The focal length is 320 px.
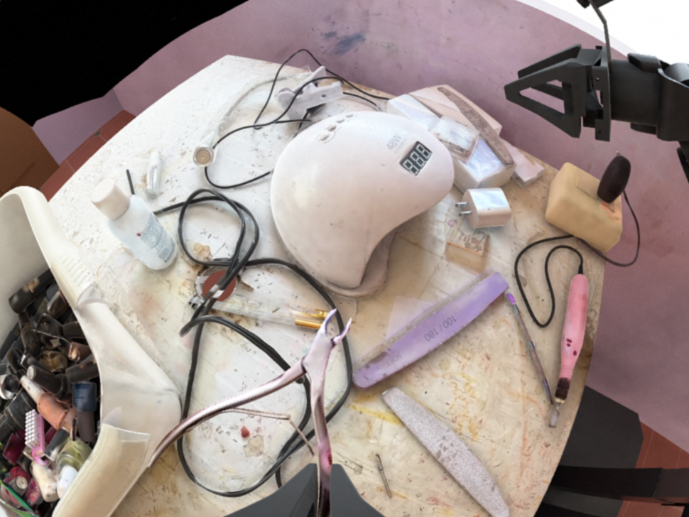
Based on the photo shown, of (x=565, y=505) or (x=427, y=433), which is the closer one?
(x=427, y=433)

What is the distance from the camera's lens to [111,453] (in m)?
0.107

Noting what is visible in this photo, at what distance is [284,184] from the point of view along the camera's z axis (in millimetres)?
281

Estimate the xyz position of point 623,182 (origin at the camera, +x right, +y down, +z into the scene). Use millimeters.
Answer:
(314, -84, 253)

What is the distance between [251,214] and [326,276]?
0.372 ft

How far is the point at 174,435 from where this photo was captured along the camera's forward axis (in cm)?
9.4

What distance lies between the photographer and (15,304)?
228mm

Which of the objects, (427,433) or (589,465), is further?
(589,465)

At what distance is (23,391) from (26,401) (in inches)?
0.49

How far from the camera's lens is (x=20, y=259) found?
240 millimetres

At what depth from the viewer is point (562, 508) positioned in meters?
0.388

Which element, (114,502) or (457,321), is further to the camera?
(457,321)

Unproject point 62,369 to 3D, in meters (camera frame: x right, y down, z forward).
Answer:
(-0.285, 0.114, 0.218)

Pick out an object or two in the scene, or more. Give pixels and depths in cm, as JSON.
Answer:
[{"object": "iridescent cuticle pusher", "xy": [521, 320], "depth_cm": 27.0}, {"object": "yellow-beige box", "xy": [570, 202], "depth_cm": 29.0}, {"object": "purple nail file", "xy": [447, 320], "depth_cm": 26.3}, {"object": "grey nail file", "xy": [437, 441], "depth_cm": 22.2}, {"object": "metal cuticle nippers", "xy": [320, 346], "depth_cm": 10.6}, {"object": "greyish mauve nail file", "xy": [489, 133], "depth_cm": 35.3}]

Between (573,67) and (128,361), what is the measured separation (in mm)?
386

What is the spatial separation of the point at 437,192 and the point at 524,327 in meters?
0.155

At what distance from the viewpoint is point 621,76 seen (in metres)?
0.155

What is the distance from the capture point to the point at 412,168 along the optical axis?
24.4 cm
